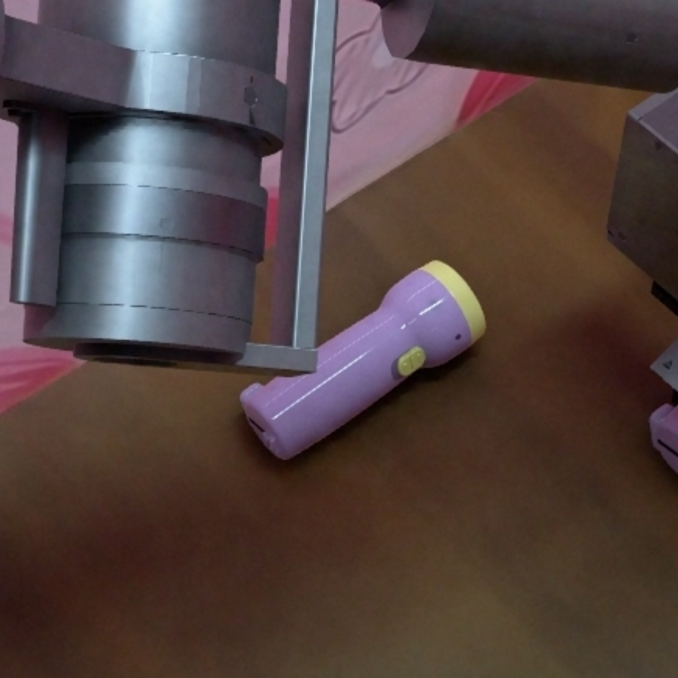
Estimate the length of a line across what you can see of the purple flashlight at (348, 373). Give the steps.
Actual size ≈ 12.3 cm
Endpoints: (259, 437), (470, 288)
Apparent size = √((470 - 259)² + (437 - 288)²) = 258 px
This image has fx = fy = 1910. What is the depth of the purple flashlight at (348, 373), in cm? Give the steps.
Depth = focal length × actual size / apparent size = 1910 × 12.3 / 258 = 91.1 cm
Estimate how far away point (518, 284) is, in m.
0.959
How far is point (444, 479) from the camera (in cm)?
89.7
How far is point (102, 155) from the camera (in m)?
0.520
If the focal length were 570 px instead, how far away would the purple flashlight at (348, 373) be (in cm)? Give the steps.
Depth = focal length × actual size / apparent size = 570 × 12.3 / 258 = 27.2 cm
